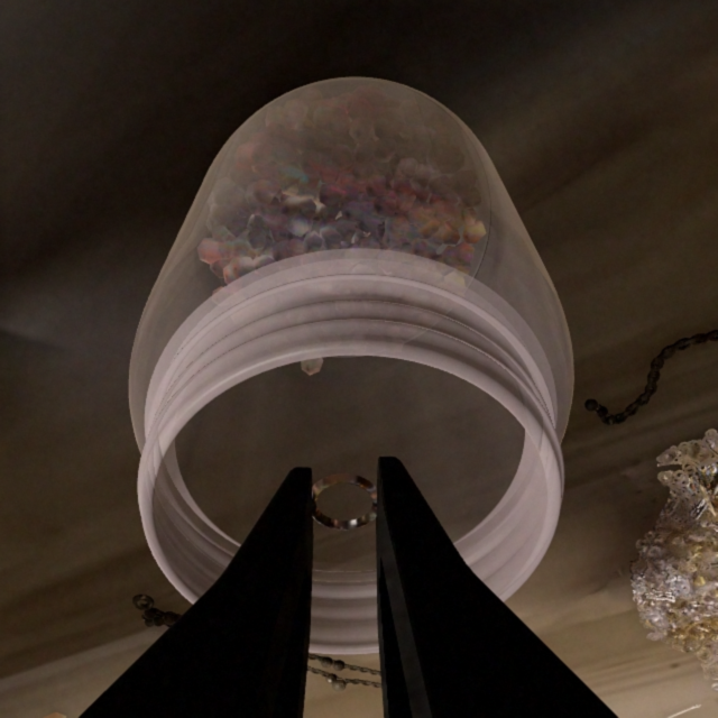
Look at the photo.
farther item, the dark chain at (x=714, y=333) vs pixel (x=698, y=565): Pixel (x=698, y=565)
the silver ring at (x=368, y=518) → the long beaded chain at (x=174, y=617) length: 22 cm
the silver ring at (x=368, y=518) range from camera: 11 cm
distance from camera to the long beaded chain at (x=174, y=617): 30 cm
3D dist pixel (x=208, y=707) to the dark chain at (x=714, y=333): 20 cm
